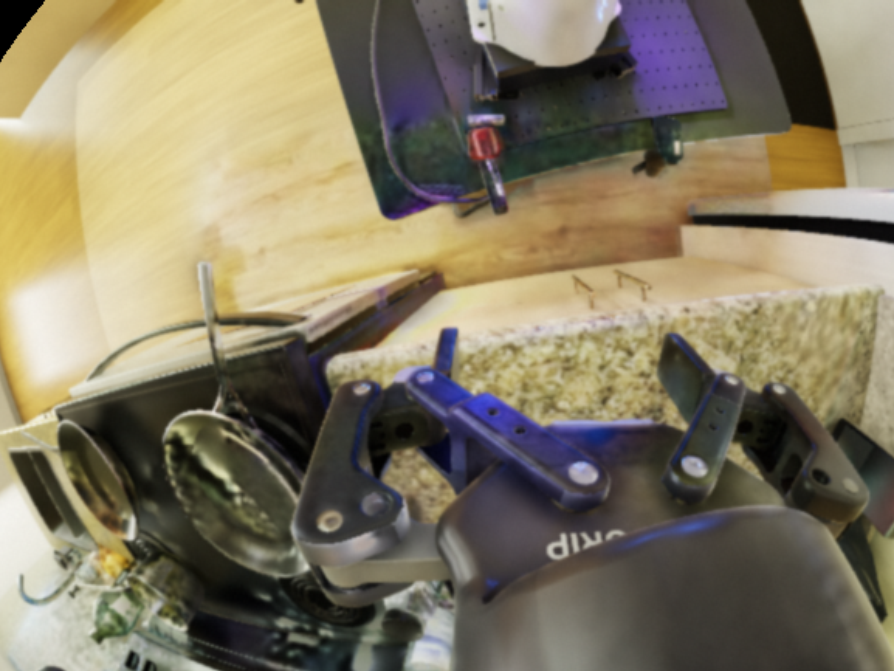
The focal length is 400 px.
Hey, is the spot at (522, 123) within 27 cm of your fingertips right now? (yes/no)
No
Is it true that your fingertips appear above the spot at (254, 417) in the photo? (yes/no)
Yes
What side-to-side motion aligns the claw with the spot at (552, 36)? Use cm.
Right by 3.4 cm
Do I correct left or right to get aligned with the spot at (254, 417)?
Left
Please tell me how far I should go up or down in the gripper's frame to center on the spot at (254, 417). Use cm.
Down by 19.9 cm
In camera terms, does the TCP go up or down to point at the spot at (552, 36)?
Up
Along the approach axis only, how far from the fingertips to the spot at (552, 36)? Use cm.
27.9 cm
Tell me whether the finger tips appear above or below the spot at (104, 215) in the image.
Below
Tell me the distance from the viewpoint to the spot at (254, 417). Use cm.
44.1 cm
